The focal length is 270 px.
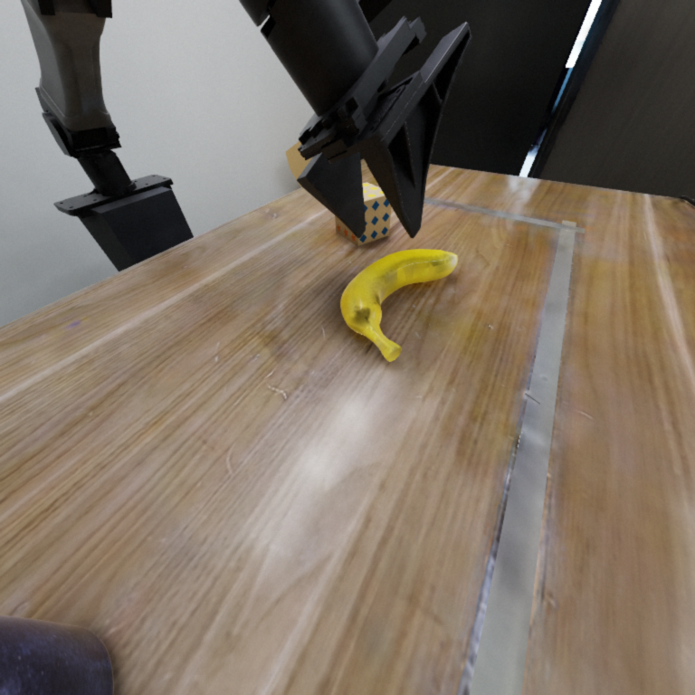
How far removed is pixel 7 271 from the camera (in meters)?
0.778

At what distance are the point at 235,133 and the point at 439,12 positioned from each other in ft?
3.556

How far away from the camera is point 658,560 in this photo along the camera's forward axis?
0.136 m

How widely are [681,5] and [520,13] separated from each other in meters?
0.515

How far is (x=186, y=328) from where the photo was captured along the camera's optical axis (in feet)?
0.857

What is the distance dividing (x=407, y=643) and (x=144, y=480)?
16.9 cm

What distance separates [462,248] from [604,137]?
1.531 metres

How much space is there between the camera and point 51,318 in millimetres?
277

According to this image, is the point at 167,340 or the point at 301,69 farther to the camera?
the point at 167,340

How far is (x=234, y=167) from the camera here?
1229 millimetres

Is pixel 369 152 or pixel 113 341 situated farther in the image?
pixel 113 341

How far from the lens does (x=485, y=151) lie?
143.8cm

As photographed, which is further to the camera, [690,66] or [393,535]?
[690,66]

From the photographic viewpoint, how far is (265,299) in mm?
289

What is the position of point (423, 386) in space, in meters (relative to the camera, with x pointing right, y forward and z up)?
(0.060, 0.210, -0.031)

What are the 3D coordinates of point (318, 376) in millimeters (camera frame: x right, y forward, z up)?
(-24, 219, -23)

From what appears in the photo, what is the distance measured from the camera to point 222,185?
3.975ft
